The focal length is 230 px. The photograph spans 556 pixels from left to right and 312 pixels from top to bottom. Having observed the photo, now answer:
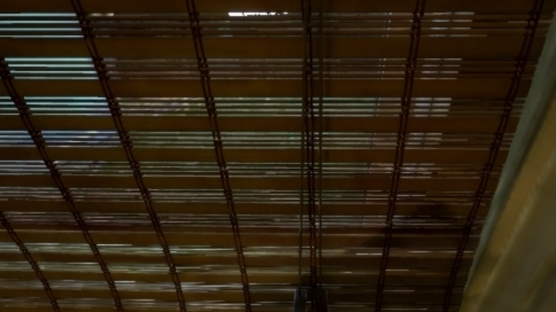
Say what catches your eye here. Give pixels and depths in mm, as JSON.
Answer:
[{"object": "bamboo blind", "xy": [83, 295], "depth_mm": 210}]

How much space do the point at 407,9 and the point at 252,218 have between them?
14.3cm

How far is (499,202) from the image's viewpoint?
0.405ft

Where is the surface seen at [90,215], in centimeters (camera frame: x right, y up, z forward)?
(-11.8, -3.6, 17.3)

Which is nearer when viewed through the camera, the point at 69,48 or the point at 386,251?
the point at 69,48

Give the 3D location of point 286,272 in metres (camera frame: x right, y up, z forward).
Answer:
(0.009, -0.083, 0.174)

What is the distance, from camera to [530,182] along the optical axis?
0.109 metres

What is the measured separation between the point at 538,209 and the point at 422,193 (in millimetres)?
60

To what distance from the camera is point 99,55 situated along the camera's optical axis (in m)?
0.121

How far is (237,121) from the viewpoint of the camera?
125mm

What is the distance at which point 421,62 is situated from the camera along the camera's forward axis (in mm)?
97

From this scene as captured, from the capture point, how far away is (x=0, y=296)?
222mm

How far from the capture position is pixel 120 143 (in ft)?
0.470

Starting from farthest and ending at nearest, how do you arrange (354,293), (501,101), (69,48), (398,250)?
(354,293)
(398,250)
(69,48)
(501,101)

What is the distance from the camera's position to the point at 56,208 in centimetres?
17.4

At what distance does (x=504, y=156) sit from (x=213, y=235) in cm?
18.4

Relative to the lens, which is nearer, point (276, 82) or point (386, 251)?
point (276, 82)

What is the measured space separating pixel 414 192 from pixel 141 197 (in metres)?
0.169
